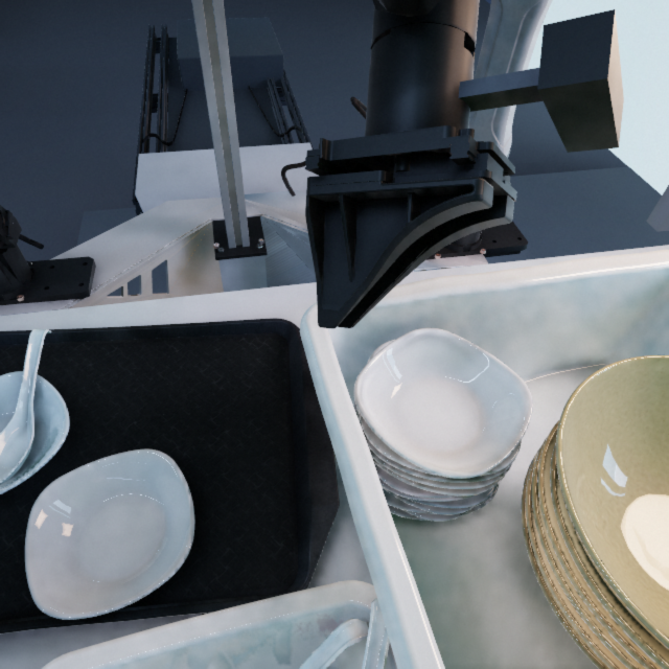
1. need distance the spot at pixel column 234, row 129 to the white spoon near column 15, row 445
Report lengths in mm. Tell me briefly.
The distance is about 406 millimeters.
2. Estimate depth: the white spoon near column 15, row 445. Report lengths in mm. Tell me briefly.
Maybe 458 millimeters.
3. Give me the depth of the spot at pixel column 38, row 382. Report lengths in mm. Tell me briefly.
Around 482 millimeters.
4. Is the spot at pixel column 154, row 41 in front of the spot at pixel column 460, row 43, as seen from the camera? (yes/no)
No
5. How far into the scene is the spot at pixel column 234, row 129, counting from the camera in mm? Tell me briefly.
The spot at pixel column 234, row 129 sits about 574 millimeters away.
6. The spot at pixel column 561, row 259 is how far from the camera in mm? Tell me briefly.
It's roughly 698 millimeters from the lens.
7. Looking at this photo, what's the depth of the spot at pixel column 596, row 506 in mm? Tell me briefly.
Around 347 millimeters.
